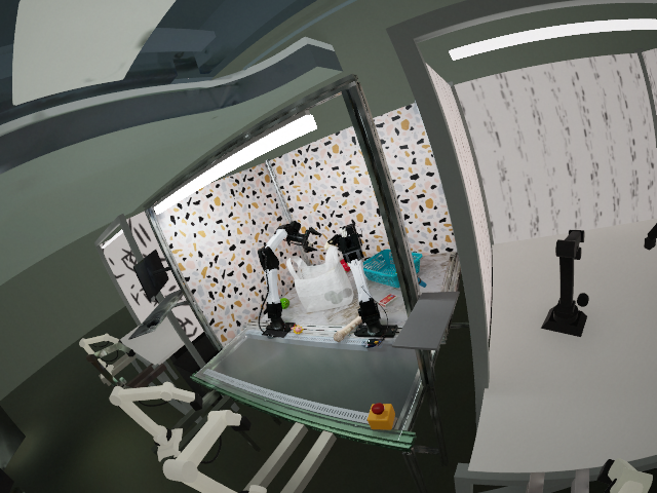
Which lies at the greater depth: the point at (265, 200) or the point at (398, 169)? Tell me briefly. the point at (265, 200)
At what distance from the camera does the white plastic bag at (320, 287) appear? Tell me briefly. I'd say 1.53 m.
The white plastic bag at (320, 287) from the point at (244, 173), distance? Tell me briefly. Just about 1.02 m.
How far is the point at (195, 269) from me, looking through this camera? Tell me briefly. 1.54 m from the camera.
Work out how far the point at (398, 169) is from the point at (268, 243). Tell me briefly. Roughly 0.90 m.
